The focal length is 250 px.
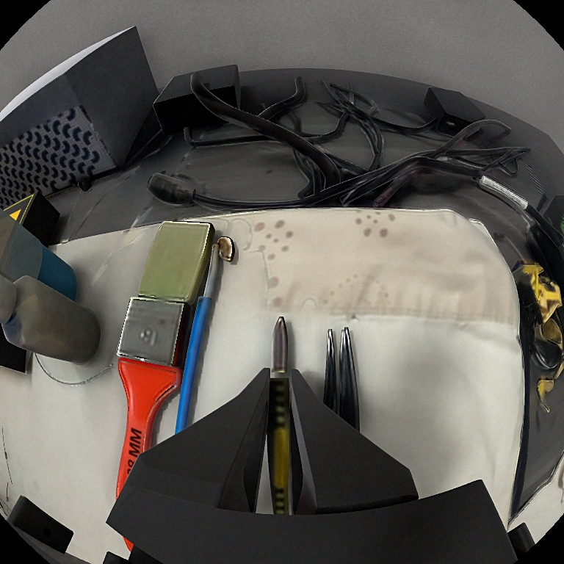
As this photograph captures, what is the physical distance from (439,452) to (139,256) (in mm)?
211

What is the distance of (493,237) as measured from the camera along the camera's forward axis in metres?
0.151

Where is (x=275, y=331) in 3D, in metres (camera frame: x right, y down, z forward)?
(-0.003, 0.023, 0.118)

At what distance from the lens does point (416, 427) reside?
10.1 centimetres

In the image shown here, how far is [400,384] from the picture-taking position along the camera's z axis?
0.112 metres

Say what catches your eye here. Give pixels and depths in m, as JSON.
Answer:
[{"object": "thin blue brush", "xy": [194, 346], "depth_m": 0.116}, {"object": "red handled paint brush", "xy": [167, 258], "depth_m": 0.132}, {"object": "black cables", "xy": [181, 189], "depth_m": 0.151}, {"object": "small grey dropper bottle", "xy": [34, 328], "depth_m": 0.075}]

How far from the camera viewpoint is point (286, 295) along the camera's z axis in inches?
5.24

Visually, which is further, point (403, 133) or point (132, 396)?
point (403, 133)

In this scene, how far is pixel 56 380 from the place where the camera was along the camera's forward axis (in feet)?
0.360

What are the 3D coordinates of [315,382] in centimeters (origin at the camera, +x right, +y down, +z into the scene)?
(1.6, 4.9, 11.6)

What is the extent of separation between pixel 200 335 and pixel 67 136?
20.1 centimetres

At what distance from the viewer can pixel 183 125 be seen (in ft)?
0.632

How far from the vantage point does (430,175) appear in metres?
0.174

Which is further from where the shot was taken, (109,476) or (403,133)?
(403,133)

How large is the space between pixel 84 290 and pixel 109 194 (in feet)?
0.301

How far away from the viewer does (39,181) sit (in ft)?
0.507

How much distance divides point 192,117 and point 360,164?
6.16 inches

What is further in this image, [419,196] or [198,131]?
[198,131]
